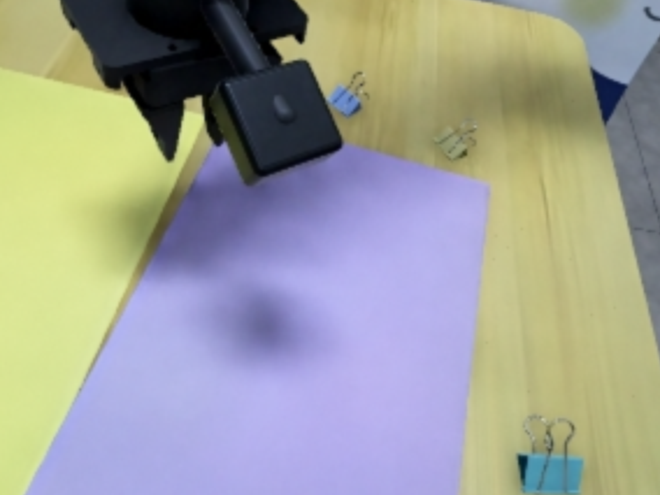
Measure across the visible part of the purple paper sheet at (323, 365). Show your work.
Physical size ≈ 21.1 cm
Edges: (123, 309), (466, 406)
Size in pixels = √((466 − 123)² + (406 − 309)²) = 356 px
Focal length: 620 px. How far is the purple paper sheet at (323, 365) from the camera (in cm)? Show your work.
Distance = focal length × physical size ÷ size in pixels = 620 × 21.1 ÷ 356 = 36.7 cm
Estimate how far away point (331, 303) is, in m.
0.394
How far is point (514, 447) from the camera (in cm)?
35.6
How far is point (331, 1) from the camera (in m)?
0.609
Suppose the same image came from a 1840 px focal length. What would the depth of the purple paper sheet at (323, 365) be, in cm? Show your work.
Distance = focal length × physical size ÷ size in pixels = 1840 × 21.1 ÷ 356 = 109.1 cm
